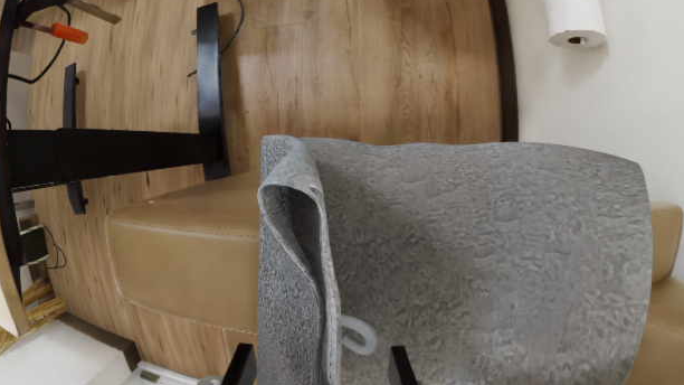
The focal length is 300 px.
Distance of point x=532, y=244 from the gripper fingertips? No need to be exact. 16 cm from the fingertips.
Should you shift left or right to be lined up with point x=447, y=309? Right, as far as I can tell.
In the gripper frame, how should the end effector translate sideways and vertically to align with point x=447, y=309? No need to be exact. It's 10 cm to the right and 2 cm down.
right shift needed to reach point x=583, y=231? yes
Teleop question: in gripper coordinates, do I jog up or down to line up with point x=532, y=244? It's up in the gripper's frame.
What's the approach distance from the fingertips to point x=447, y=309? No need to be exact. Estimated 6 cm.
